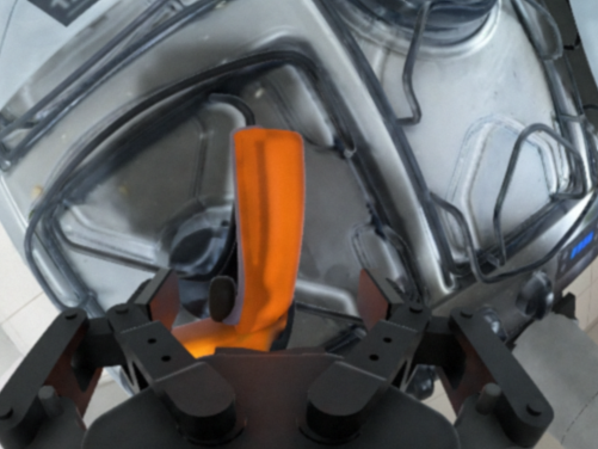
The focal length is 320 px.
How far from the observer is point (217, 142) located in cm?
20.1

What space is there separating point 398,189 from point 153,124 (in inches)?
6.71

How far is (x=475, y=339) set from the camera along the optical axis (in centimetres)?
8.5

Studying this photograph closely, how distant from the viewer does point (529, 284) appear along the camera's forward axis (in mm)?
248

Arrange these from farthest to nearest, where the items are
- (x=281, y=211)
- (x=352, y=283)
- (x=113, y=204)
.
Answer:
(x=352, y=283) > (x=113, y=204) > (x=281, y=211)

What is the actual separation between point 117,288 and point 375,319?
19.5 cm

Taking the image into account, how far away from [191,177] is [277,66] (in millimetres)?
93

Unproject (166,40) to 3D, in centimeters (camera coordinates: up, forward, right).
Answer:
(12.2, 17.4, -8.3)

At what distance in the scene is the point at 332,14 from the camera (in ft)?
0.59

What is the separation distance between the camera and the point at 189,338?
0.16 meters

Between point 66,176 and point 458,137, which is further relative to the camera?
point 458,137

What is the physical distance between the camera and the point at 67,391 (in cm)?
6.6

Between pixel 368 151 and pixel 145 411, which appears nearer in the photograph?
pixel 145 411

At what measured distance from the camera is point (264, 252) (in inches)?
5.86

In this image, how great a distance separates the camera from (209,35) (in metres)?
0.18

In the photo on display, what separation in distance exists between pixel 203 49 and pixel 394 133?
13.7 cm

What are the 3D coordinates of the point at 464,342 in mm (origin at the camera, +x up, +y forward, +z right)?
(-36, 88, 53)
